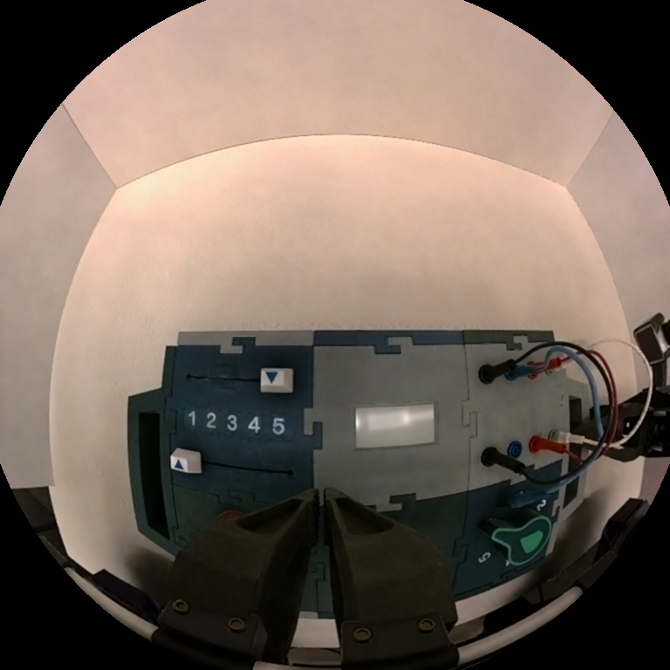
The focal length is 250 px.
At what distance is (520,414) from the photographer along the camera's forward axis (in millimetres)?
136

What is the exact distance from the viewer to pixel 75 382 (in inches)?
8.56

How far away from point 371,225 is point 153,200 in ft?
1.238

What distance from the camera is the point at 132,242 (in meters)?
0.279

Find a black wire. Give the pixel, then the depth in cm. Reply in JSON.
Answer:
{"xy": [597, 363], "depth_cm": 6.2}

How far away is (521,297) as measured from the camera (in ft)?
0.818

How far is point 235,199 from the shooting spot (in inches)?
11.44

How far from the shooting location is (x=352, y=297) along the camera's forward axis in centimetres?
24.7

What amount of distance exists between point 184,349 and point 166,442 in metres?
0.068

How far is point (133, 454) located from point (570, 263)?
1.993 feet

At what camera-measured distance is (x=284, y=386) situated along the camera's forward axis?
0.425 ft

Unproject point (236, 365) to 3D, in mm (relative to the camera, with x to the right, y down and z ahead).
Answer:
(-62, 20, 147)

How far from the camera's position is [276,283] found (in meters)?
0.252

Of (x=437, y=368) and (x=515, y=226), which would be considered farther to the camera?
(x=515, y=226)

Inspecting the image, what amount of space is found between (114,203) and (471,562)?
2.427ft

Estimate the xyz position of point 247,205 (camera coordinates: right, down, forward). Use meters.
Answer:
(-0.118, -0.174, 0.286)

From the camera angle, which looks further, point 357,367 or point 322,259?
point 322,259

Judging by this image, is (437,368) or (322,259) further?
(322,259)
